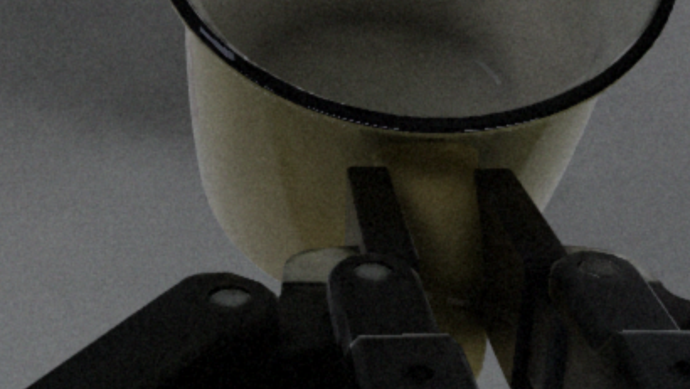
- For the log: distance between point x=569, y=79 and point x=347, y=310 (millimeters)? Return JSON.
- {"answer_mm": 121}
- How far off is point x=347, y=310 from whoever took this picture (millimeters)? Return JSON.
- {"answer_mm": 120}
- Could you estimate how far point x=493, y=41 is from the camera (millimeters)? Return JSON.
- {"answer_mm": 255}
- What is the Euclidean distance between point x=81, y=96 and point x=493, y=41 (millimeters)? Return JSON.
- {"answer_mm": 126}
